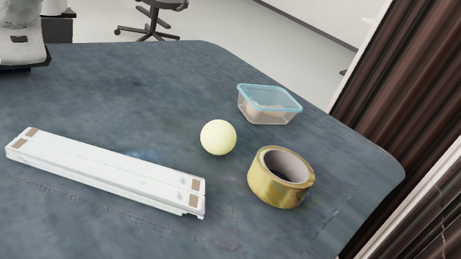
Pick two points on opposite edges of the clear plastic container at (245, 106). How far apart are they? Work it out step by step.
Actual span ≈ 14.7 cm
Edge pixels: (237, 104), (288, 122)
Span in the image = √((288 − 237)² + (122 − 104)²) = 54 px
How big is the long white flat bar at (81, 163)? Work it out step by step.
Actual span ≈ 31.0 cm
Edge pixels: (10, 142), (204, 200)
Span in the image = √((204 − 10)² + (200 − 142)²) = 202 px
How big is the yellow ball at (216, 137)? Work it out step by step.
Actual span ≈ 7.1 cm
Edge pixels: (200, 137), (236, 137)
Span in the image = 236 − 200 = 36 px
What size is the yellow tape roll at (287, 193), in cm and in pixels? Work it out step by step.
Actual span ≈ 11.3 cm
Edge pixels: (252, 163), (308, 191)
Span in the image = √((308 − 252)² + (191 − 163)²) = 63 px
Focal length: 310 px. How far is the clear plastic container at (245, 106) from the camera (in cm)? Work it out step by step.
Depth = focal length × actual span ÷ span in the image = 310 × 14.7 ÷ 54 = 84.4 cm
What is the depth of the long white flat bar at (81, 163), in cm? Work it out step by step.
Depth = focal length × actual span ÷ span in the image = 310 × 31.0 ÷ 202 = 47.6 cm
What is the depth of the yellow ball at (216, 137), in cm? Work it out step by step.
Depth = focal length × actual span ÷ span in the image = 310 × 7.1 ÷ 36 = 61.1 cm
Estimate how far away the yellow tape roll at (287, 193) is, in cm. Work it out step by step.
Depth = focal length × actual span ÷ span in the image = 310 × 11.3 ÷ 63 = 55.6 cm
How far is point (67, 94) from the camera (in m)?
0.641
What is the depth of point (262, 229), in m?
0.507
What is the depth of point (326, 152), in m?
0.780
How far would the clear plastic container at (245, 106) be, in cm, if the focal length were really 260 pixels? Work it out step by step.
Depth = focal length × actual span ÷ span in the image = 260 × 14.7 ÷ 54 = 70.8 cm
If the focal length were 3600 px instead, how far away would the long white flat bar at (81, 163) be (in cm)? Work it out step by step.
Depth = focal length × actual span ÷ span in the image = 3600 × 31.0 ÷ 202 = 552.5 cm
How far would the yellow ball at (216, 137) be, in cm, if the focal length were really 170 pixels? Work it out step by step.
Depth = focal length × actual span ÷ span in the image = 170 × 7.1 ÷ 36 = 33.5 cm
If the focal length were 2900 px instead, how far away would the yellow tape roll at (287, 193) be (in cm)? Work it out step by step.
Depth = focal length × actual span ÷ span in the image = 2900 × 11.3 ÷ 63 = 520.2 cm
